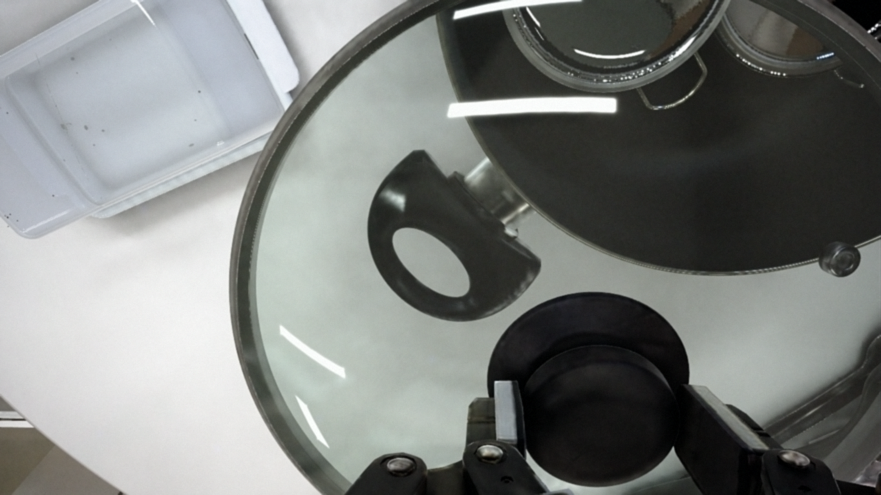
Query: the move, not forward, that aims the claw at the white rectangular container at pixel (281, 58)?
Result: 5.6 inches left and 4.8 inches up to line up with the white rectangular container at pixel (281, 58).
Query: After a 7.7 inches push forward along its pointing axis, is the end effector still shy of the white rectangular container at pixel (281, 58)? Answer yes or no.
Result: No.
